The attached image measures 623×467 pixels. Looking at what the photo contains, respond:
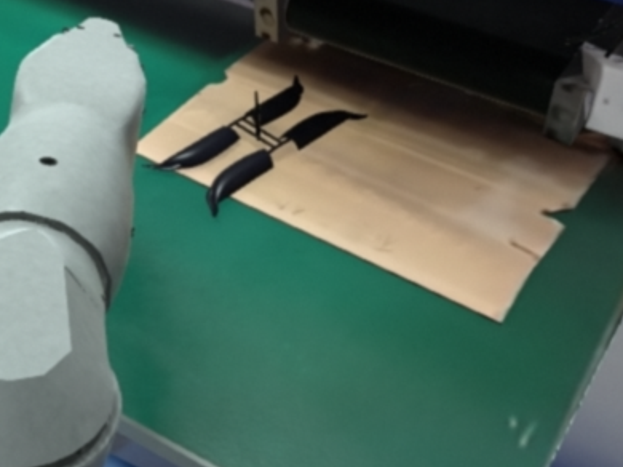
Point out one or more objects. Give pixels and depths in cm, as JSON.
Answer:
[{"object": "attached moulding", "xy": [248, 175], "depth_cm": 96.9}]

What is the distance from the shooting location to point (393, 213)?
93.9 centimetres

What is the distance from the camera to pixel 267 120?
1.048 m

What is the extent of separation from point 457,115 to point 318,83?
188mm

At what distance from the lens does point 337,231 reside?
36.15 inches

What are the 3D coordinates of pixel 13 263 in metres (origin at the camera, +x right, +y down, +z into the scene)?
(-0.137, 0.014, 0.389)

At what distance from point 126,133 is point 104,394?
0.898ft

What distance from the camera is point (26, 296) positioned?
0.372m

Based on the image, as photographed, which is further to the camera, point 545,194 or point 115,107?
point 545,194

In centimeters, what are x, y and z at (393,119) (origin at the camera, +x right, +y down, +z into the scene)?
(10.4, -14.3, 106.4)

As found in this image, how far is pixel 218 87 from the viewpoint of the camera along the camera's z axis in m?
1.111

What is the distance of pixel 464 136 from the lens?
3.410 feet

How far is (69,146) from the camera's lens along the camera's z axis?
1.687 feet

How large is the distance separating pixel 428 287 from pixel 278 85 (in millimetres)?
392

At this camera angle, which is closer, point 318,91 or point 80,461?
point 80,461

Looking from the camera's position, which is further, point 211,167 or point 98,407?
point 211,167

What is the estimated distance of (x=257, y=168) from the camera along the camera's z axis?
38.47 inches

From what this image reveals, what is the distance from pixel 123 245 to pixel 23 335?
0.502 feet
